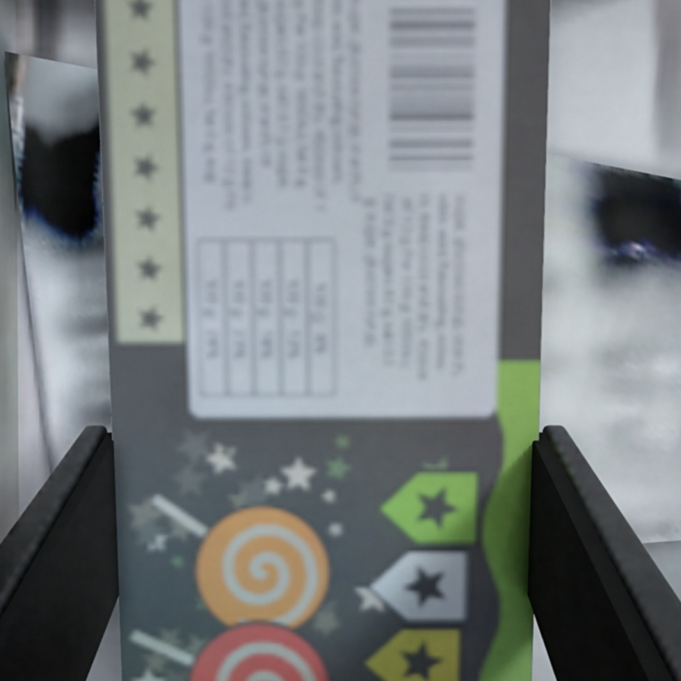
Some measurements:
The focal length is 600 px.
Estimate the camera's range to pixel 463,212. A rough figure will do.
About 0.11 m
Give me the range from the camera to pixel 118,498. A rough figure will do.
About 0.11 m
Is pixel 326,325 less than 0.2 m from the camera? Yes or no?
Yes
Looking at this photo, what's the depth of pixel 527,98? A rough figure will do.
About 0.11 m
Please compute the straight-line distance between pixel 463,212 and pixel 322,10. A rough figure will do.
About 0.04 m
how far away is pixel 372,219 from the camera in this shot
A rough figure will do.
About 0.11 m
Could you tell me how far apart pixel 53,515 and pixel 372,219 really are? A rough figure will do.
About 0.07 m
